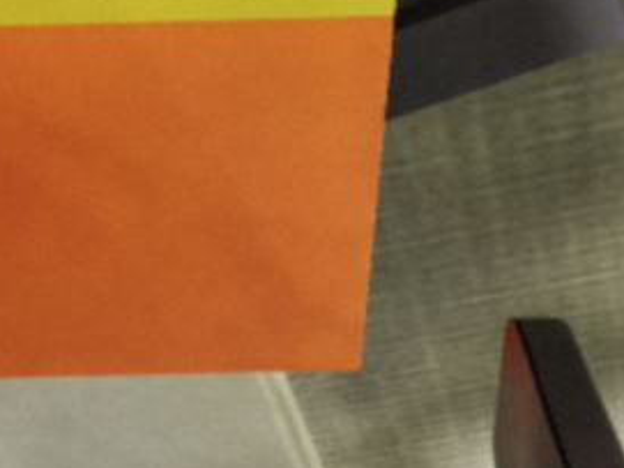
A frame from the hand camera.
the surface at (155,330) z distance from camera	0.318 m
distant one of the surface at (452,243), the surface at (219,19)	the surface at (452,243)
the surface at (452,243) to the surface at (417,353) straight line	0.165 m
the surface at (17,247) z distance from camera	0.290 m
